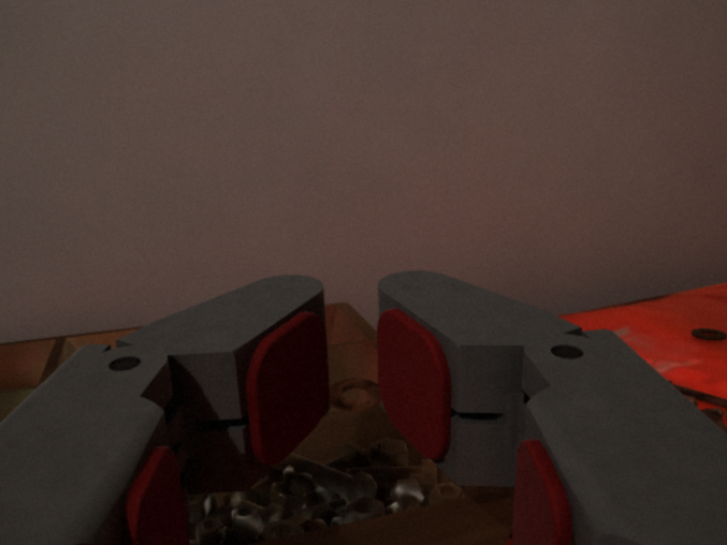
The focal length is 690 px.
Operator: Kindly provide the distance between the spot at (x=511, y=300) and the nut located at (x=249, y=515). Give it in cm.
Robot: From the spot at (x=511, y=300) to the nut located at (x=249, y=515) it is 9.5 centimetres.
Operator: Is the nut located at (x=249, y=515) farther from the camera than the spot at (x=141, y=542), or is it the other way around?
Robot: Between the nut located at (x=249, y=515) and the spot at (x=141, y=542), the more distant from the lens is the nut located at (x=249, y=515).
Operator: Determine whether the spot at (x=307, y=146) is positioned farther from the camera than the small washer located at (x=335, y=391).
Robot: yes
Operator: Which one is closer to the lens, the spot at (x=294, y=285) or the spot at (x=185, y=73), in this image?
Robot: Out of the spot at (x=294, y=285) and the spot at (x=185, y=73), closest to the camera is the spot at (x=294, y=285).
